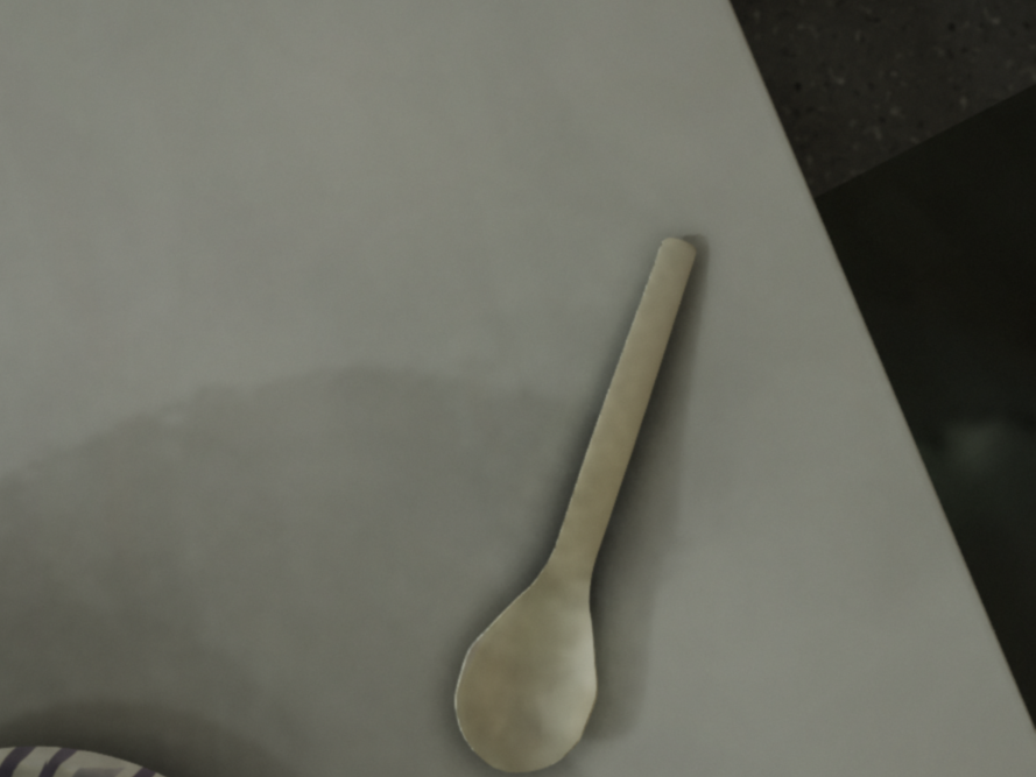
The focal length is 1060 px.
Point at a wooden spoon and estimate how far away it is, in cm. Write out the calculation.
Position in the image: (540, 638)
Edge pixels: (500, 769), (677, 238)
Apparent size = √((677 - 500)² + (769 - 238)²) = 560 px
Physical size ≈ 14.8 cm
Distance = focal length × physical size / apparent size = 1060 × 14.8 / 560 = 28.0 cm
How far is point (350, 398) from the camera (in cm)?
29.3
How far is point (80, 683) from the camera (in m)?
0.30
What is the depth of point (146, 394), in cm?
29.9
